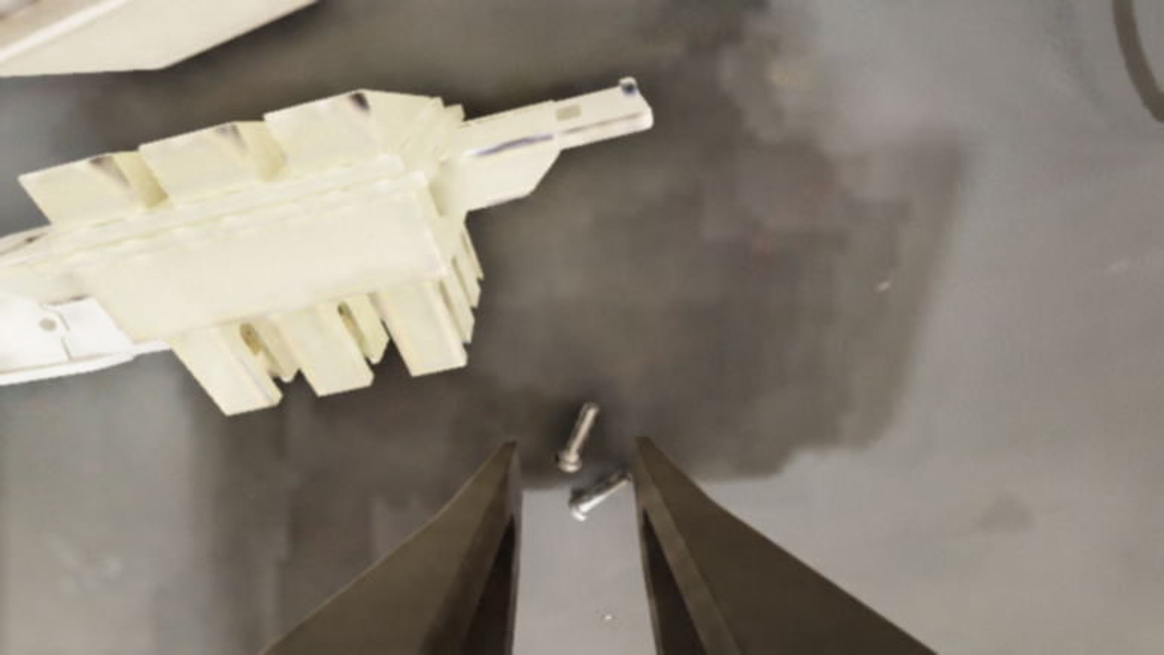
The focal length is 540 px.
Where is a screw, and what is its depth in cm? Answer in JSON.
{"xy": [570, 463], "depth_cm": 12.0}
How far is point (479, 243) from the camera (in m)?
0.101
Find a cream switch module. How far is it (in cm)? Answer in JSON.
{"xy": [378, 214], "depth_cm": 6.5}
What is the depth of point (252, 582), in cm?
14.3
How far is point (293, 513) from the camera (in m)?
0.131
